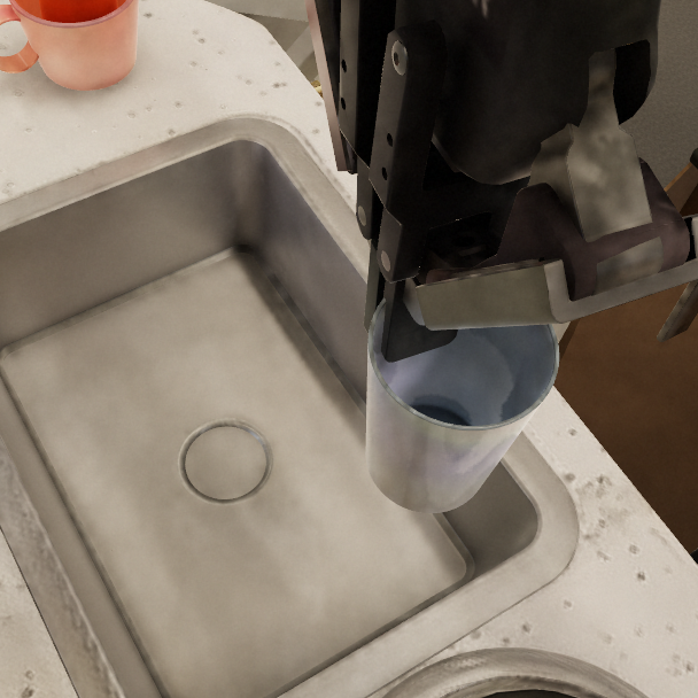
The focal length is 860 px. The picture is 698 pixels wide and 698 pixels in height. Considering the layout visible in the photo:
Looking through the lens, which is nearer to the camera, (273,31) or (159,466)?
(159,466)

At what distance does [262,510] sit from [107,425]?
0.083m

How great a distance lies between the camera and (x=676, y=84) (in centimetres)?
129.8

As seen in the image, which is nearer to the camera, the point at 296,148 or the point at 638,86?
the point at 638,86

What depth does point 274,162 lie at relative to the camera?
0.397 metres

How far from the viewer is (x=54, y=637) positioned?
0.275m

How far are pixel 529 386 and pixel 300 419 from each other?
182 millimetres

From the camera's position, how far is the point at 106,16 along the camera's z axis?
0.378 m

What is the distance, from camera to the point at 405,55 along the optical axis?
0.501 ft

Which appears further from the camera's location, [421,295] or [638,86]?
[421,295]

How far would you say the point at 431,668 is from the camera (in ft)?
0.897

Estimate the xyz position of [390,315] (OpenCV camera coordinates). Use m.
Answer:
(0.011, -0.008, 0.224)

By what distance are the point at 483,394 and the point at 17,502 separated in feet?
0.548

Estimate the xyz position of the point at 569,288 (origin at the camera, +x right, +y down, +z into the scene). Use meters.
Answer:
(0.036, -0.009, 0.142)

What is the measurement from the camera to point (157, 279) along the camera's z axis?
17.10 inches

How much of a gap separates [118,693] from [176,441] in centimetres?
14.2

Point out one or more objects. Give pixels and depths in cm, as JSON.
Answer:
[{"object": "orange container", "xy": [84, 67], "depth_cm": 39.5}]

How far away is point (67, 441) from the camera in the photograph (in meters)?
0.385
